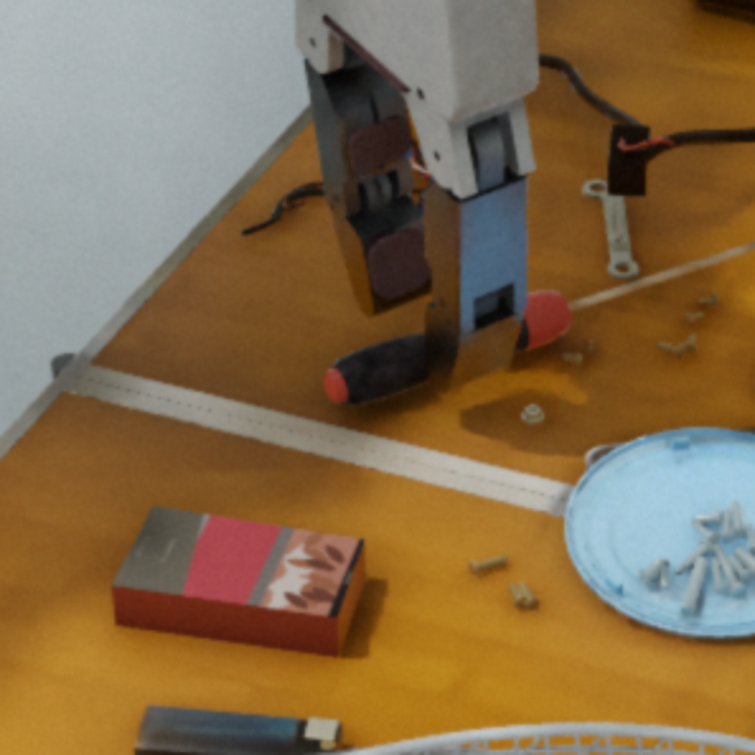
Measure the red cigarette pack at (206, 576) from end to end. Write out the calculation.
Physical size ~ 9.7 cm
Opposite edges: (122, 563), (358, 601)
Size in pixels = sqrt((358 - 122)**2 + (601 - 563)**2) = 239 px
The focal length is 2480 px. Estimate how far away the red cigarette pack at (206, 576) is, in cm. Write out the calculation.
Distance from the camera = focal length * physical size / size in pixels = 2480 * 9.7 / 239 = 100.7 cm
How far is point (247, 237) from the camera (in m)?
1.258
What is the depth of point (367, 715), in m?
0.982
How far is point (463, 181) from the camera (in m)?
1.013
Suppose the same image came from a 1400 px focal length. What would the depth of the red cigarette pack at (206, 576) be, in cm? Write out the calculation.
Distance from the camera = focal length * physical size / size in pixels = 1400 * 9.7 / 239 = 56.8 cm
